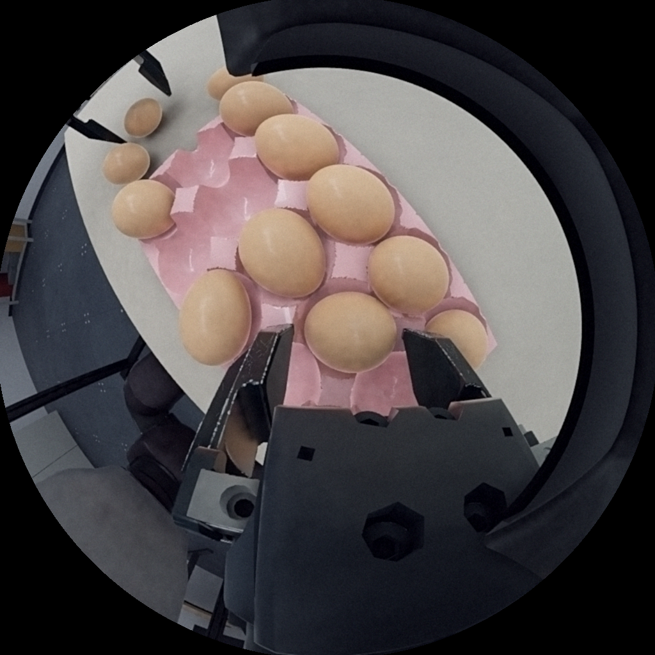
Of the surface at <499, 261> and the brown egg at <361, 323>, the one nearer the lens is the brown egg at <361, 323>.
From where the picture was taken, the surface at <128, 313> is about 14.2 centimeters away.
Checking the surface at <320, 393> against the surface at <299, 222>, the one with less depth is the surface at <299, 222>.
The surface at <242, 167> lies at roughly 10.6 centimeters from the camera.
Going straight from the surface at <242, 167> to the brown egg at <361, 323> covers 11.5 centimeters.
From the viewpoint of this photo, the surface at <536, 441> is 3.5 centimeters away.
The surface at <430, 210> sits 13.3 centimeters from the camera.
